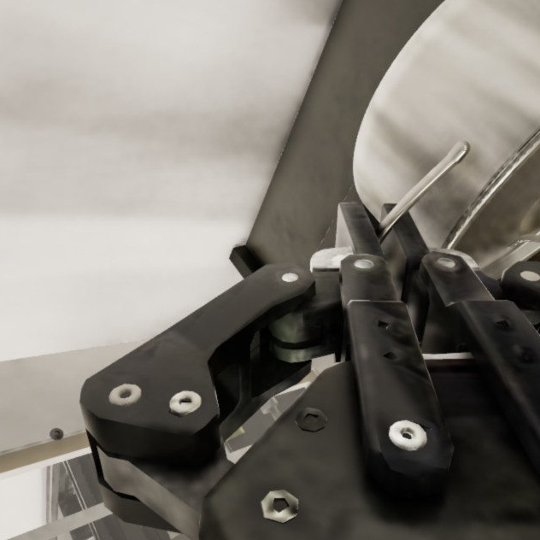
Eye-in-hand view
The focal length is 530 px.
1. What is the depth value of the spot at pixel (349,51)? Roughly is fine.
about 29 cm
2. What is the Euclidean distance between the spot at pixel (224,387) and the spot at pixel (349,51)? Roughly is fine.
about 23 cm
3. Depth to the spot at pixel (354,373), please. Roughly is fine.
about 9 cm
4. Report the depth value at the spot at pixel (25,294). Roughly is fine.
about 31 cm
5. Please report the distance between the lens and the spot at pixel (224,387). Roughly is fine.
about 11 cm
